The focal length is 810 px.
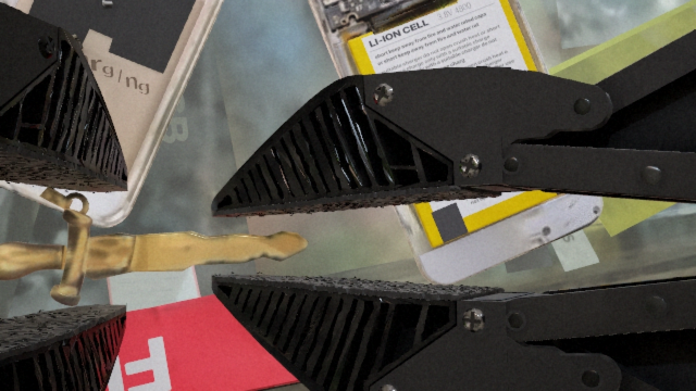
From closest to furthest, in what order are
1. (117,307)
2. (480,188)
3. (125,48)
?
(480,188) → (117,307) → (125,48)

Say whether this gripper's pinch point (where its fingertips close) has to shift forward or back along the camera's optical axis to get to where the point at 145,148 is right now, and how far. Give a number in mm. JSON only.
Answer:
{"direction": "forward", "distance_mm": 109}

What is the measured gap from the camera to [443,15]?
31.6 cm

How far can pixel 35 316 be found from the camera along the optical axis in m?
0.178

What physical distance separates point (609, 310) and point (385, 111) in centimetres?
5.9

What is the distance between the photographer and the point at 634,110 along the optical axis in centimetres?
15.2

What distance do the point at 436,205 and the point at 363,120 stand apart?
0.464 feet

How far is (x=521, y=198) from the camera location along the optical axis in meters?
0.314

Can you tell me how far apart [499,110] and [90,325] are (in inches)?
3.69

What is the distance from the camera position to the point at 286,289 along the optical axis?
18.0cm

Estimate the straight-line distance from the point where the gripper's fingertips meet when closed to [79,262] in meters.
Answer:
0.009

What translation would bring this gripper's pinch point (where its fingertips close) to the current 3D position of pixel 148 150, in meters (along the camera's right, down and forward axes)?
(-0.017, -0.030, 0.109)

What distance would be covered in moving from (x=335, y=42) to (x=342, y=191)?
0.504 feet

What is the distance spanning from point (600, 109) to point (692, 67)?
0.017 metres

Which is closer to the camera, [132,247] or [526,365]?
[526,365]

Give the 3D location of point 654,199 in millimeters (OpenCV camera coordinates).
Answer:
(62, 1, 163)

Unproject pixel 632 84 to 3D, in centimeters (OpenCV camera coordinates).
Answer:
(5.2, -2.0, 14.8)

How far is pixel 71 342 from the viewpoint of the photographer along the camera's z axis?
0.157m

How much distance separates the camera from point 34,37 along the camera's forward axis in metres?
0.146

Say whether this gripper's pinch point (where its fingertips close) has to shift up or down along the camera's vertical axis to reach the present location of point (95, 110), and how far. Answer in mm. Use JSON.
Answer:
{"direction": "up", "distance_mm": 31}

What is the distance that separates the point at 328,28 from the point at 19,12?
0.183 m

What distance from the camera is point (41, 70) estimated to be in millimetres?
148

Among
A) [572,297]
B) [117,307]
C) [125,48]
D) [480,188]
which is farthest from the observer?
[125,48]

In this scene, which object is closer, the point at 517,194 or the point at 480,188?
the point at 480,188

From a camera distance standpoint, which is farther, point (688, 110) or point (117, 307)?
point (117, 307)

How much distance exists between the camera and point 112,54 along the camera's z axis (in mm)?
313

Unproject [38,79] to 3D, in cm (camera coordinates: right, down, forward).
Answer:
(-5.6, -2.1, 14.7)
